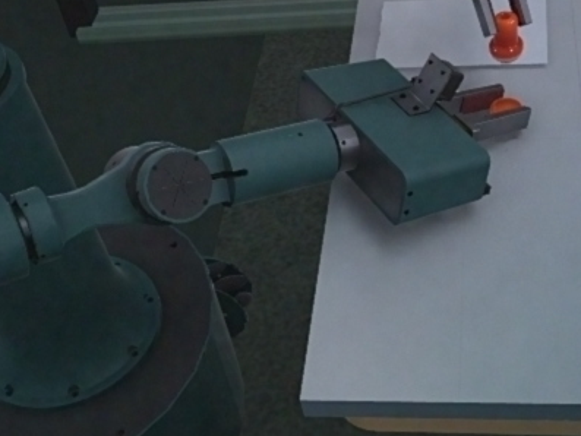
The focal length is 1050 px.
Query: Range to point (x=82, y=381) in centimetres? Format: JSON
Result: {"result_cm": 128.9}
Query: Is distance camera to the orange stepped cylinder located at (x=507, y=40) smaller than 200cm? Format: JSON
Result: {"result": true}
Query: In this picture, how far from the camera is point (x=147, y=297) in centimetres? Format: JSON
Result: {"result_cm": 138.1}
